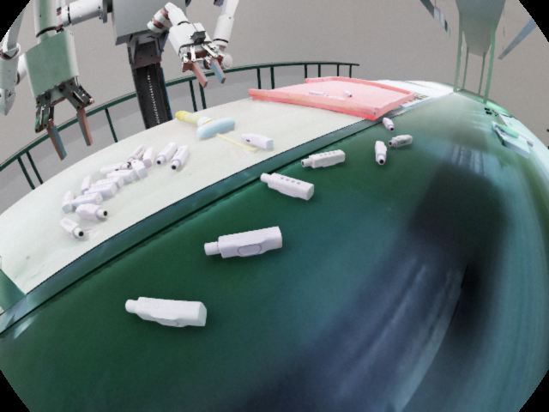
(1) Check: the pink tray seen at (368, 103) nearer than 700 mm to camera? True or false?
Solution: True.
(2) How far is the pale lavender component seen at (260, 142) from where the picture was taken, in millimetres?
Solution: About 286 mm.
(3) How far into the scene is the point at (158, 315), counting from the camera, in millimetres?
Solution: About 107 mm.
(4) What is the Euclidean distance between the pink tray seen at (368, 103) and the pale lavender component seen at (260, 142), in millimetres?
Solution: About 349 mm.
